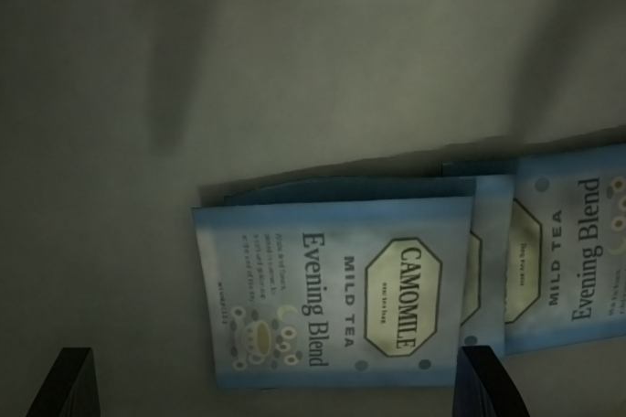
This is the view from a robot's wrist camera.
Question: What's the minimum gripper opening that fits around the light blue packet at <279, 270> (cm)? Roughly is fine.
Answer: 8

